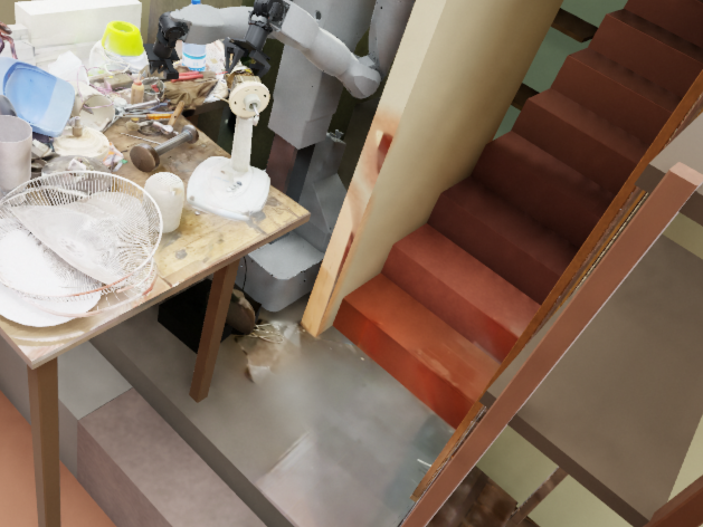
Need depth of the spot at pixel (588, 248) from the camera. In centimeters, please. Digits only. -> 127
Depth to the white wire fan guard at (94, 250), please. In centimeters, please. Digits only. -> 153
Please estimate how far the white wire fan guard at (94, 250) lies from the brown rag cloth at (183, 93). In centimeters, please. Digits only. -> 85
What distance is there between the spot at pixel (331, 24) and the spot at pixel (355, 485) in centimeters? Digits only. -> 153
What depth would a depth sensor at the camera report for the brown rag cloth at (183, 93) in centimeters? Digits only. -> 217
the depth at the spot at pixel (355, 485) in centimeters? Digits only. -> 217
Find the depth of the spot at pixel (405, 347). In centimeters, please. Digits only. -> 247
